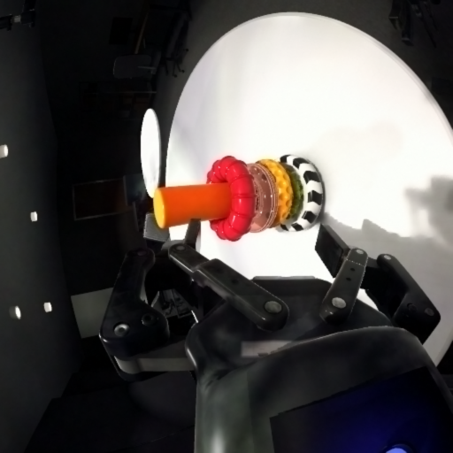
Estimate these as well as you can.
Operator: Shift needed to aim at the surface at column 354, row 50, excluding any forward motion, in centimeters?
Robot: 12.4cm right and 17.5cm up, roughly.
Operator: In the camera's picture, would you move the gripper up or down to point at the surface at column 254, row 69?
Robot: It has to go up to point at the surface at column 254, row 69.
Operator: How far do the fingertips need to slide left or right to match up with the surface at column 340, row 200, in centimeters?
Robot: 11.4cm right, more or less.
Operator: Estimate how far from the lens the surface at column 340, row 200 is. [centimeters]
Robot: About 25.5cm from the camera.
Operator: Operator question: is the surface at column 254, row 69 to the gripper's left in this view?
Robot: no
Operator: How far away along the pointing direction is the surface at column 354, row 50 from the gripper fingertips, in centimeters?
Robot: 9.2cm forward.
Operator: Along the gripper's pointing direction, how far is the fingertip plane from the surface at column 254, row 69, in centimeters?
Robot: 26.1cm forward.
